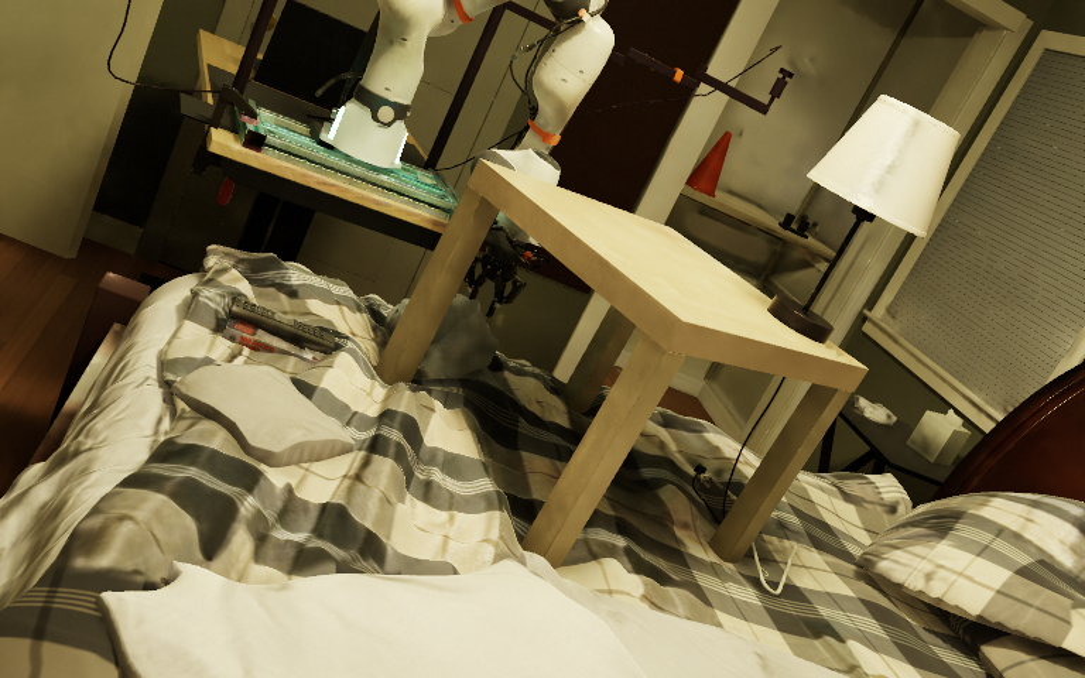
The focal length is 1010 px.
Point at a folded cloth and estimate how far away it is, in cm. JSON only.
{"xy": [257, 430], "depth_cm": 132.3}
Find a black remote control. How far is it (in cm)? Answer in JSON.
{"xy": [284, 331], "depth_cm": 168.5}
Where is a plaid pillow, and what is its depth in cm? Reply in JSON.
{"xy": [1020, 541], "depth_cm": 207.1}
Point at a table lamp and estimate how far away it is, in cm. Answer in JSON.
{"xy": [870, 175], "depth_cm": 163.4}
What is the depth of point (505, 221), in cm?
204.8
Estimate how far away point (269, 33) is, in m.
3.298
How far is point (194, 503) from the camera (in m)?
1.135
